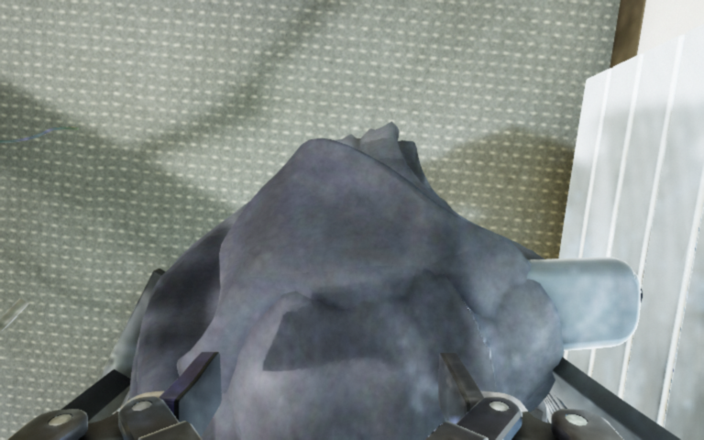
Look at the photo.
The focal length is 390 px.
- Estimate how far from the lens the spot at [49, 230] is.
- Approx. 37.3 in.
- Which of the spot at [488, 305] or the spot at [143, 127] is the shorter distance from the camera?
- The spot at [488, 305].
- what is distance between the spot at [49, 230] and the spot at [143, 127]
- Approx. 13.7 in.
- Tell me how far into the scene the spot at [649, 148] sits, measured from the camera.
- Approx. 21.8 in.
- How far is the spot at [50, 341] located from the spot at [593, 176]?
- Approx. 50.4 in.
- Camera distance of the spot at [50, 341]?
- Approx. 38.3 in.
